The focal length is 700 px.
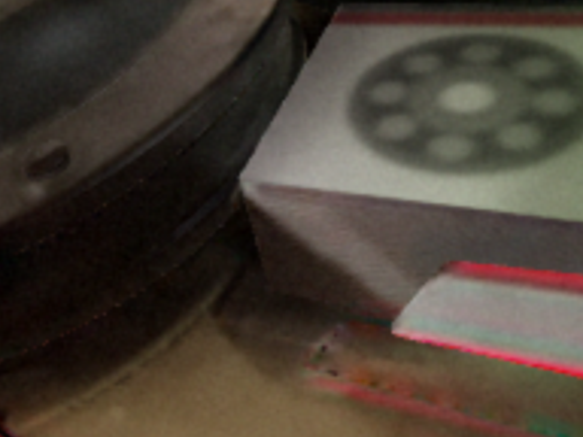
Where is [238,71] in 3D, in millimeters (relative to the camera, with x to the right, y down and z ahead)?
(-12, -29, 136)

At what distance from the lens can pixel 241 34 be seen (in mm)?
141

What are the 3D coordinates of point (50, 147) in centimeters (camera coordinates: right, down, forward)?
(-4.5, -1.3, 12.0)

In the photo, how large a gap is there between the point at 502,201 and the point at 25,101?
0.088m

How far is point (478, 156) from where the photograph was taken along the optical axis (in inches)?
5.27

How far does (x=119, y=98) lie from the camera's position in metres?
0.133

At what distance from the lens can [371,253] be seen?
14.1 cm

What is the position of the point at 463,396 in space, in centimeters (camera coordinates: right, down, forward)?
(2.9, 3.2, 14.1)

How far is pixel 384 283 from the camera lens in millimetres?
147

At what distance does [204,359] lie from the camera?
15.3 centimetres

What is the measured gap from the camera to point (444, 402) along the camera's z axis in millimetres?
140

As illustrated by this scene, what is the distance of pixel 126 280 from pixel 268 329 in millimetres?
36

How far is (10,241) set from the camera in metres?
0.114

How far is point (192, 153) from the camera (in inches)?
5.41
